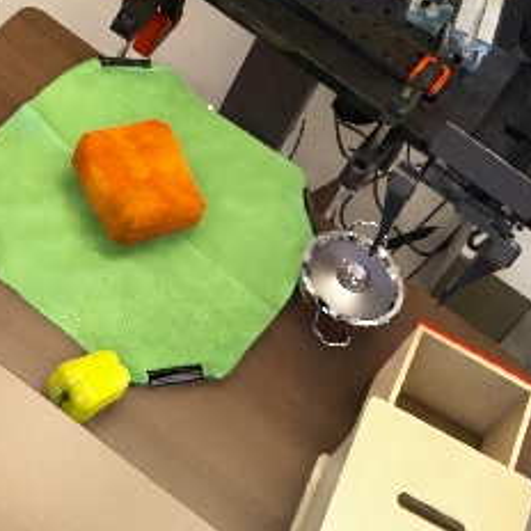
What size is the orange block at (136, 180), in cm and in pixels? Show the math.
Physical size ~ 10.3 cm
Edge pixels: (114, 128), (161, 235)
Size in the image = sqrt((161 - 114)**2 + (235 - 128)**2) = 117 px
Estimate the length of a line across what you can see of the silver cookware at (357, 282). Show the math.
Physical size ~ 9.8 cm
Edge pixels: (313, 239), (392, 317)
Size in the image = sqrt((392 - 313)**2 + (317 - 239)**2) = 111 px
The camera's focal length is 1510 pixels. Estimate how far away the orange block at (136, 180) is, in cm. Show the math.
Distance from the camera = focal length * physical size / size in the image = 1510 * 10.3 / 117 = 132.9 cm
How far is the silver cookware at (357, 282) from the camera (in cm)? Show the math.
Distance from the camera = focal length * physical size / size in the image = 1510 * 9.8 / 111 = 133.3 cm
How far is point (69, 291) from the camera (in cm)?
127.0
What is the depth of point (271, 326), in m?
1.32
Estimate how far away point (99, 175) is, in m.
1.29
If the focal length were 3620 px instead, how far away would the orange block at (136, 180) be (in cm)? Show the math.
Distance from the camera = focal length * physical size / size in the image = 3620 * 10.3 / 117 = 318.7 cm
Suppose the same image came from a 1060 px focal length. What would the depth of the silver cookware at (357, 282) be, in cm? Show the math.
Distance from the camera = focal length * physical size / size in the image = 1060 * 9.8 / 111 = 93.6 cm
